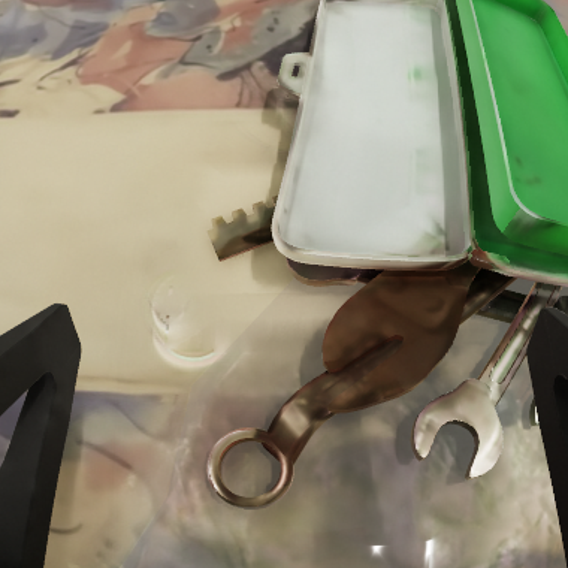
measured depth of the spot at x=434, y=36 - 28.6 cm.
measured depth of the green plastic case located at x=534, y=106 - 22.6 cm.
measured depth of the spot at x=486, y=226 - 19.5 cm.
